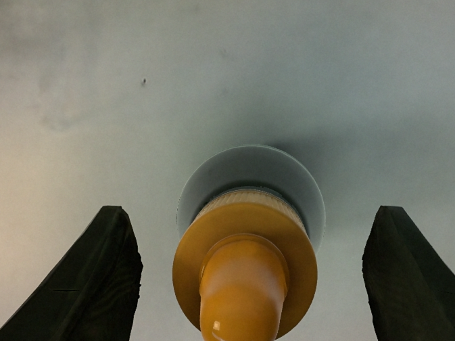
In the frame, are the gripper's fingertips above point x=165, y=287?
Yes.
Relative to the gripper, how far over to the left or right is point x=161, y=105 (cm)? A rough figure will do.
Around 5 centimeters to the left.
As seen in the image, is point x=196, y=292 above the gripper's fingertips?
No.
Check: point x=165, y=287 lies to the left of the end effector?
Yes.
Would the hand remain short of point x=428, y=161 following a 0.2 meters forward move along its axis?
No.
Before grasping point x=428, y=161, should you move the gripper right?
Yes.
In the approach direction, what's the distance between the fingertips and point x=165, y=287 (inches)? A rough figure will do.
3 inches ahead.
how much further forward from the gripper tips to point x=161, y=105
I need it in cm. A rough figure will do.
Around 14 centimeters forward.
